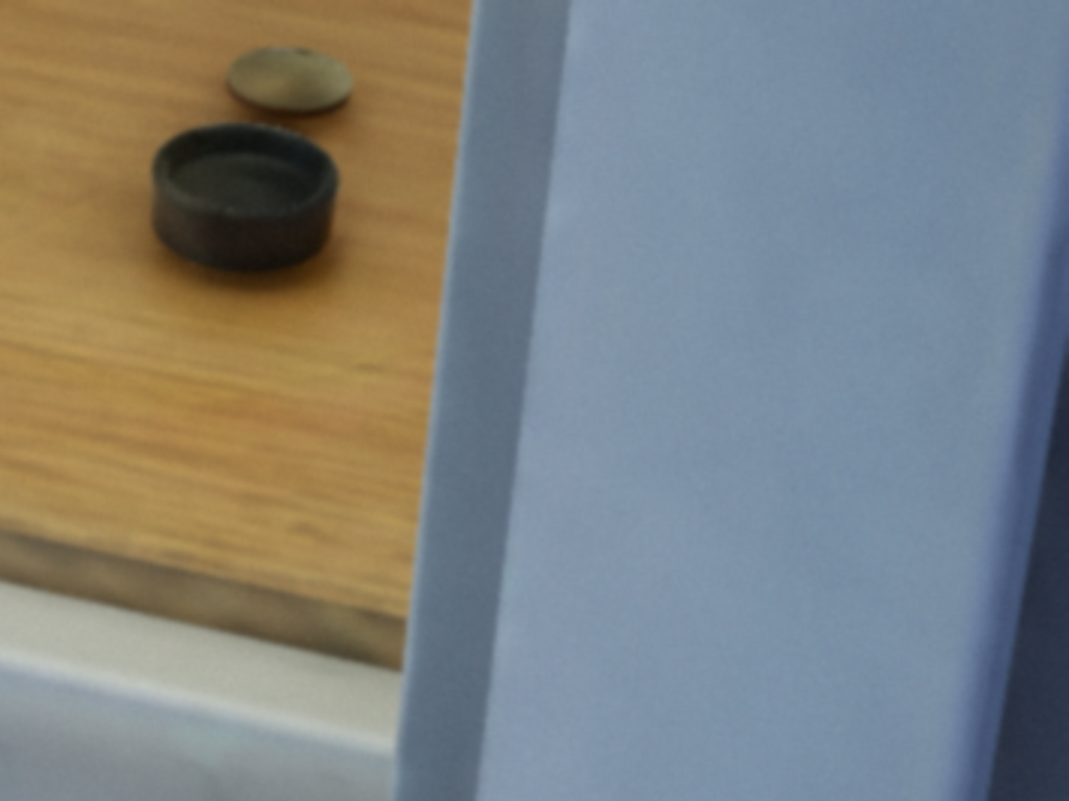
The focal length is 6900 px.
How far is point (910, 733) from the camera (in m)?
0.699
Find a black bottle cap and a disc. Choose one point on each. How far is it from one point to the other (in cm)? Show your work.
Black bottle cap: pixel (251, 188), depth ≈ 94.3 cm
Disc: pixel (275, 76), depth ≈ 97.7 cm
Gap across the image ≈ 2.0 cm
Depth gap = 97.7 − 94.3 = 3.4 cm
Distance = √(gap across the image² + depth gap²) = √(2.0² + 3.4²) = 3.9 cm
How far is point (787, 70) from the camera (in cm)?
66.4
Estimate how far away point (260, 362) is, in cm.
92.0
